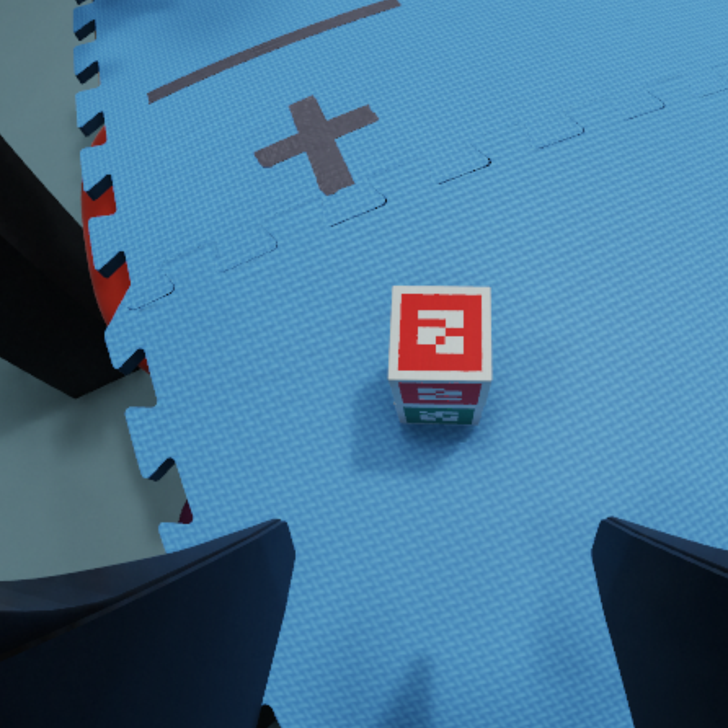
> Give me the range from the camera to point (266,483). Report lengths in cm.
24.6
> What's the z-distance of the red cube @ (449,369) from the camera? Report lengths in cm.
18.6
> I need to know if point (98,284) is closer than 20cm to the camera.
No.
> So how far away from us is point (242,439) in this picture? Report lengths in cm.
25.4
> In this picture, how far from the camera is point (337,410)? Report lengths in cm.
25.3
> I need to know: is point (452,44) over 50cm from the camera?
No.
